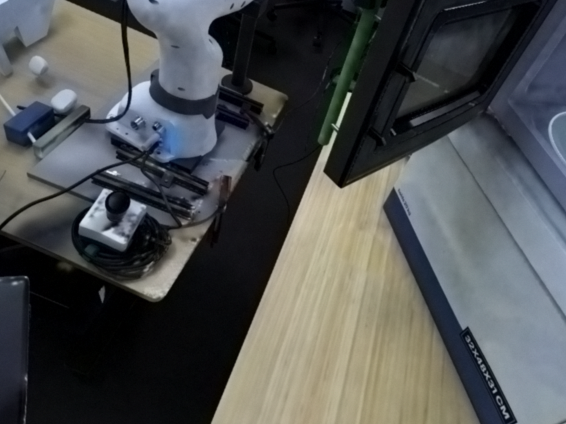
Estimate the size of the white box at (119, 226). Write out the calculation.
True span ≈ 9.8 cm
Opposite edges: (90, 207), (142, 241)
Span in pixels = √((142 − 90)² + (241 − 207)²) = 62 px
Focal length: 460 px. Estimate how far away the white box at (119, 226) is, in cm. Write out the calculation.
Depth = focal length × true span ÷ span in pixels = 460 × 9.8 ÷ 62 = 72.7 cm
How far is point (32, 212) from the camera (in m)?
0.792
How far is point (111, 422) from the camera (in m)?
1.248
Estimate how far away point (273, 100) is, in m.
1.217
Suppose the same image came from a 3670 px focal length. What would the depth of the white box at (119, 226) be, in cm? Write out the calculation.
Depth = focal length × true span ÷ span in pixels = 3670 × 9.8 ÷ 62 = 580.1 cm
